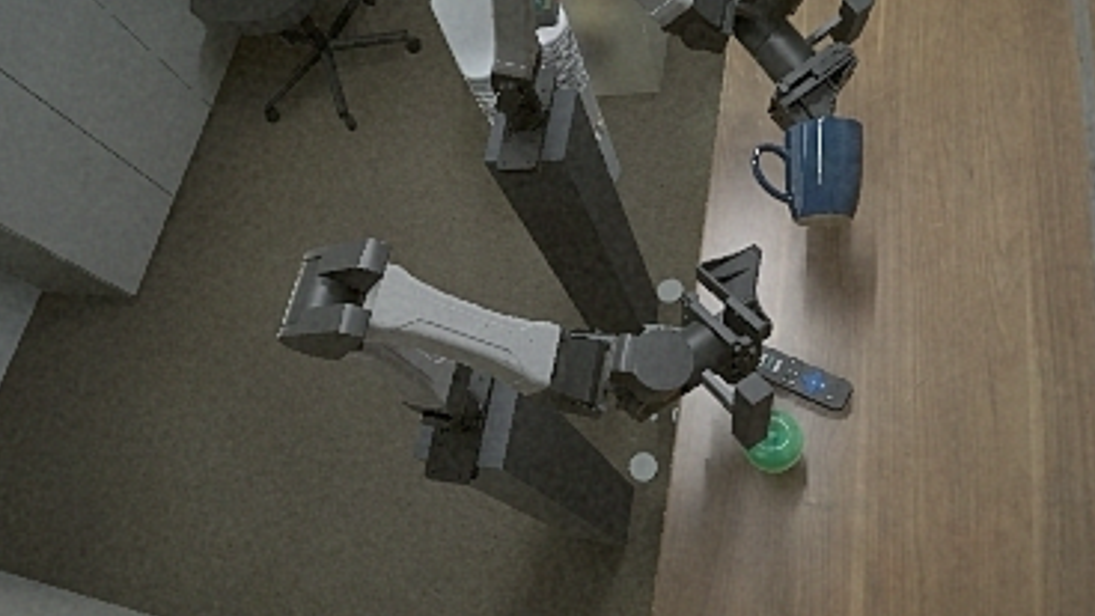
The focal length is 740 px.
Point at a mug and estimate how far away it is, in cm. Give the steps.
Location: (828, 168)
Endpoints: (806, 122), (806, 226)
Apparent size = 226 - 122 = 104 px
Real size ≈ 11.4 cm
Depth = focal length * real size / apparent size = 740 * 11.4 / 104 = 81.1 cm
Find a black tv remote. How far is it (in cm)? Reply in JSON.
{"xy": [792, 376], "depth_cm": 90.8}
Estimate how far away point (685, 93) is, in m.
2.208
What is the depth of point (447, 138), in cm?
244.0
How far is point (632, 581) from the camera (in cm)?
172.5
